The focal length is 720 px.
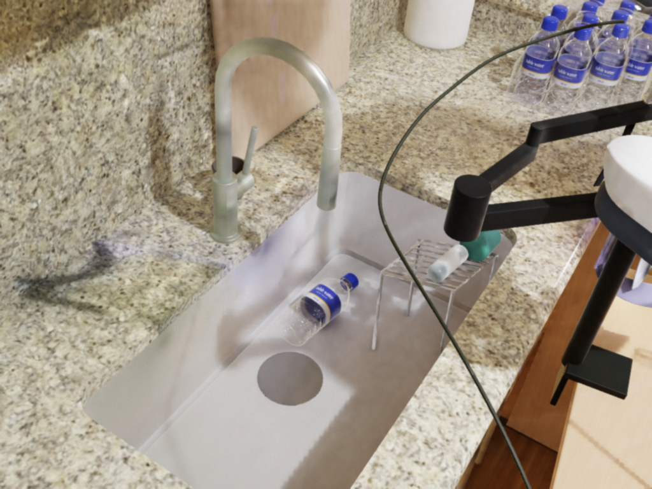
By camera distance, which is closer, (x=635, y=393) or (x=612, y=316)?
(x=635, y=393)

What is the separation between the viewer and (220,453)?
107.9 centimetres

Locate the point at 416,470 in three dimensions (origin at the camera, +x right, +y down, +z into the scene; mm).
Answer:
(106, 265, 841)

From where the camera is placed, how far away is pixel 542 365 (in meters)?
1.62

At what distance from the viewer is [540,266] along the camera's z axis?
44.31 inches

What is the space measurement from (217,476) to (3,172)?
1.701 feet

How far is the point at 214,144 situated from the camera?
1.26 m

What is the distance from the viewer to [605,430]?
0.94m

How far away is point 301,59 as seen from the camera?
2.805 feet

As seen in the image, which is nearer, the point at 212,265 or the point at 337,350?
the point at 212,265

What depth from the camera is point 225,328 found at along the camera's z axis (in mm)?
1163

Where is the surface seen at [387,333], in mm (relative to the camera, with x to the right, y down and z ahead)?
(110, 160, 1282)

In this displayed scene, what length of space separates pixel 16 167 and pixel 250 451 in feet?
1.73

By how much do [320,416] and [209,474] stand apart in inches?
7.72

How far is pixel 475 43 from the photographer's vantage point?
66.88 inches

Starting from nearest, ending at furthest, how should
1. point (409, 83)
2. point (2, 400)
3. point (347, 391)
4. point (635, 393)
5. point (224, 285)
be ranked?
1. point (2, 400)
2. point (635, 393)
3. point (224, 285)
4. point (347, 391)
5. point (409, 83)

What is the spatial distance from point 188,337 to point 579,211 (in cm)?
58.3
